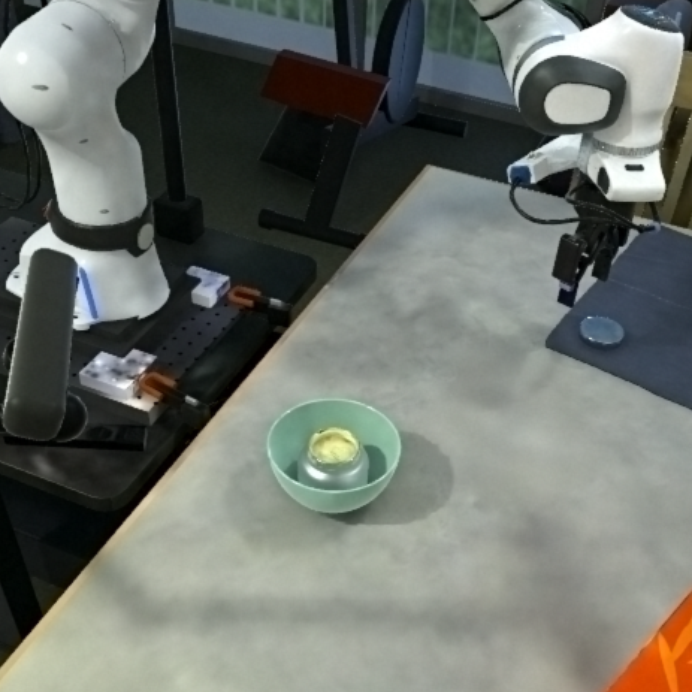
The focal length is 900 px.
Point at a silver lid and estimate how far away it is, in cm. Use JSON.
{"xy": [610, 338], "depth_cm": 127.8}
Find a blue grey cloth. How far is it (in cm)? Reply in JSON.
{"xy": [679, 320], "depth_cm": 134.2}
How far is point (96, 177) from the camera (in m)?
1.079
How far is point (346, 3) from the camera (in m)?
2.494
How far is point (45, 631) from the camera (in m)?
0.907
